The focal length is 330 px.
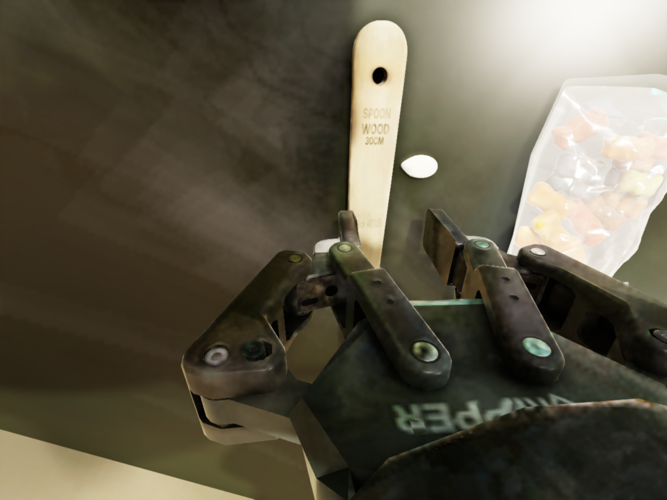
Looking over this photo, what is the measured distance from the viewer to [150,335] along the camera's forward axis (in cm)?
21.1

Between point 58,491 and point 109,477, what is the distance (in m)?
0.03

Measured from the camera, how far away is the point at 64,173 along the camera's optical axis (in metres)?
0.16

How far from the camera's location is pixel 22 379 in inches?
8.65

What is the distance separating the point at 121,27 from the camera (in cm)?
13.6

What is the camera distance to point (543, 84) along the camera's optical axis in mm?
159

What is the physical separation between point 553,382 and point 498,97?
138mm

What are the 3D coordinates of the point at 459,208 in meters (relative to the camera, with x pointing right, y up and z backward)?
(0.071, 0.023, -0.187)

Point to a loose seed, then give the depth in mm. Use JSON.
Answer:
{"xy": [414, 169], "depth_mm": 170}

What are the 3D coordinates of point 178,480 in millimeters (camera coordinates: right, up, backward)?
(-132, -197, -285)

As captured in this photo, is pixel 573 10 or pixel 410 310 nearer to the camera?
pixel 410 310

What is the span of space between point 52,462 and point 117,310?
0.485 ft

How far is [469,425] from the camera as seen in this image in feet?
0.22

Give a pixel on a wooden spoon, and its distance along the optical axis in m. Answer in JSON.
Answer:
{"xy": [367, 136], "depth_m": 0.155}

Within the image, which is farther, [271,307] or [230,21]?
[230,21]

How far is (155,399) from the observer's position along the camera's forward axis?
238 millimetres

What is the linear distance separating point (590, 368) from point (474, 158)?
122mm

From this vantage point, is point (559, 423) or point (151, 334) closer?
point (559, 423)

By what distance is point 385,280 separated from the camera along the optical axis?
9.8cm
